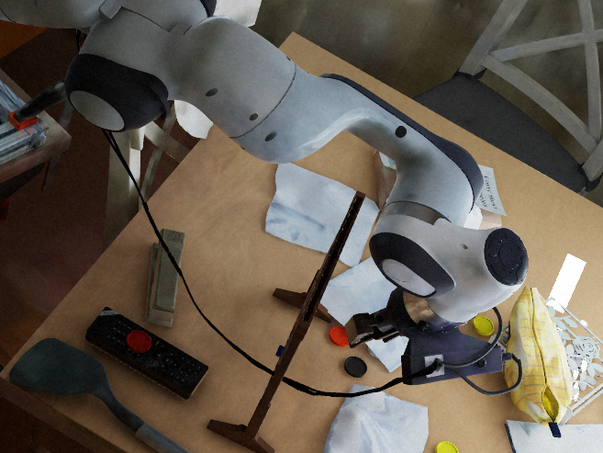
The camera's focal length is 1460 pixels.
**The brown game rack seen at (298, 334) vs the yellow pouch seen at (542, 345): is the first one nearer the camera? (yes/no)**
yes

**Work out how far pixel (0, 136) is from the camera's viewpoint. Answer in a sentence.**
Measured from the camera, pixel (0, 136) is 2.08 m away.

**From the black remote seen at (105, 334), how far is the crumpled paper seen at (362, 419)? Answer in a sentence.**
Between the black remote seen at (105, 334) and the crumpled paper seen at (362, 419), the distance is 0.36 m.

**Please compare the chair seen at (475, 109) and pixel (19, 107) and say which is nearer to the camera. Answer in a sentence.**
Looking at the chair seen at (475, 109) and pixel (19, 107), what sits nearer the lens is pixel (19, 107).

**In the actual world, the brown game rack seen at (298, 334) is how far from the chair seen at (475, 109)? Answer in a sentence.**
The distance from the brown game rack seen at (298, 334) to the chair seen at (475, 109) is 1.31 m.

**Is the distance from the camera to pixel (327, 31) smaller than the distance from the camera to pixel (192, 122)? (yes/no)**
no

